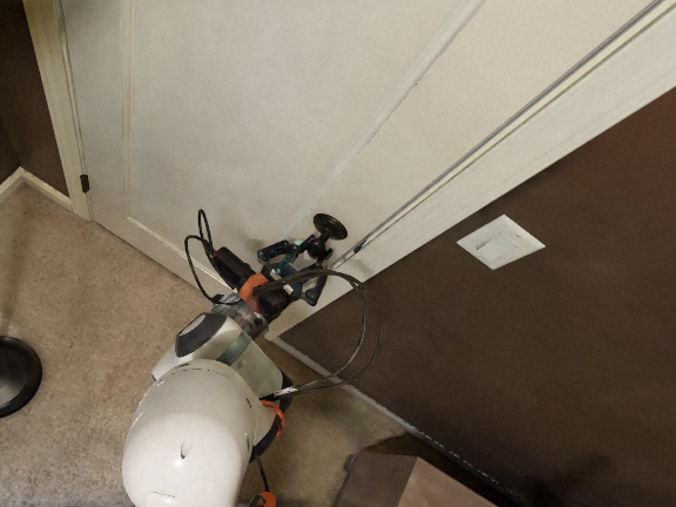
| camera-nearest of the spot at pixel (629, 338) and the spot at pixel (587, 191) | The spot at pixel (587, 191) |
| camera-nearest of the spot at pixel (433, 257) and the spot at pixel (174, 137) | The spot at pixel (433, 257) |
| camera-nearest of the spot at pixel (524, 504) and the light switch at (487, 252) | The light switch at (487, 252) |
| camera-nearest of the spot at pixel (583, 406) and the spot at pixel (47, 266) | The spot at pixel (583, 406) |
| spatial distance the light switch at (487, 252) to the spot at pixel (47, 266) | 136.0 centimeters |
